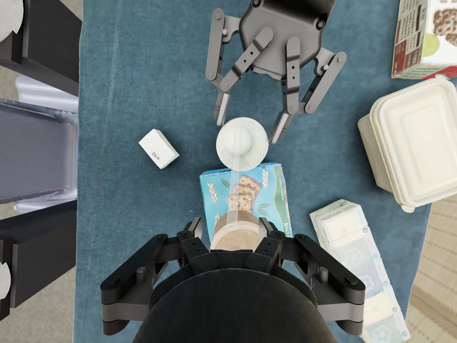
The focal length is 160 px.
the small white box at column 159, row 148 measured width - 4.1cm
the small white box at column 159, row 148 length estimate - 6.1cm
sensor-to-white paper cup at column 254, row 139 distance - 27.0cm
line length the small white box at column 159, row 148 to the white paper cup at column 254, row 139 - 16.3cm
depth at the clear straw at column 234, row 184 - 17.9cm
the small white box at column 159, row 148 z distance from camera - 27.1cm
